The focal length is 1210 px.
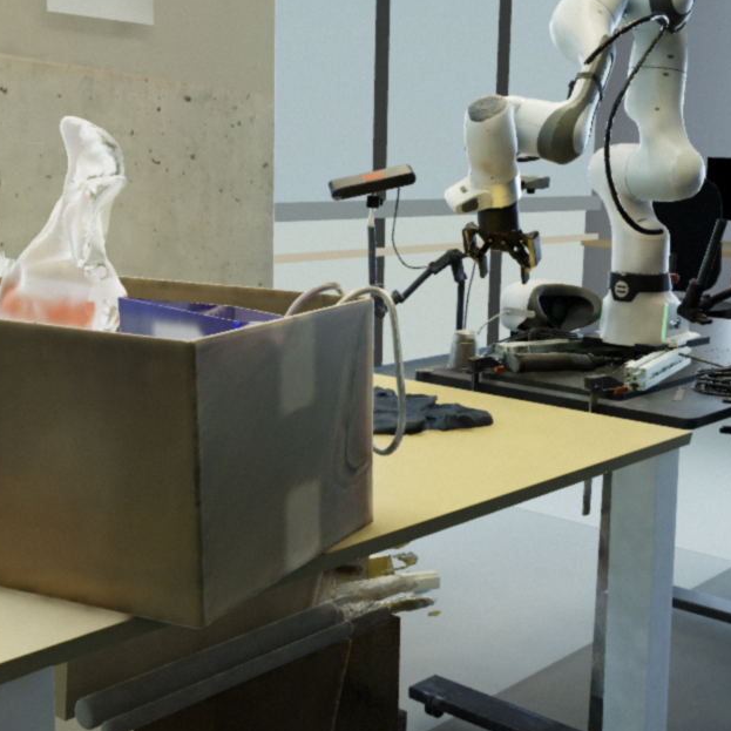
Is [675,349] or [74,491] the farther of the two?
[675,349]

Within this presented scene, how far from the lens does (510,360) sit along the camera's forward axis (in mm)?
2276

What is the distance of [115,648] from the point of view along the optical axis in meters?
1.96

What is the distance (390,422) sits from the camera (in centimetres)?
181.1

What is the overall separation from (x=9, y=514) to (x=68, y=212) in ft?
1.01

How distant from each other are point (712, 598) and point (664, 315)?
112.1 centimetres

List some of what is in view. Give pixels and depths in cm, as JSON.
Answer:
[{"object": "dark blue clothing", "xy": [435, 419], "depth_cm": 187.5}, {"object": "metal cup", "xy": [465, 338], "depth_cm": 237.1}]

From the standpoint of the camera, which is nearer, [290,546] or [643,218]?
[290,546]

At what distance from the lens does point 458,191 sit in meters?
2.10

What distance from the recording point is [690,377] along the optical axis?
2.29 m

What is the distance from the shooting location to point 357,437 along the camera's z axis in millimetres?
1324

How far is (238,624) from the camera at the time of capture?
2.17m

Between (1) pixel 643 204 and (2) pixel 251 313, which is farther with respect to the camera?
(1) pixel 643 204

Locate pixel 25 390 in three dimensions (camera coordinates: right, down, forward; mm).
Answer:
(-307, 22, 1103)

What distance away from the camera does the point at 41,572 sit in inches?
44.84

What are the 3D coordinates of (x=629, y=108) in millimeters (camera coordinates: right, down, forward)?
(508, -494, 2320)

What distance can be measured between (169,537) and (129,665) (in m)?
1.01

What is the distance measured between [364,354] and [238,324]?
23.7 cm
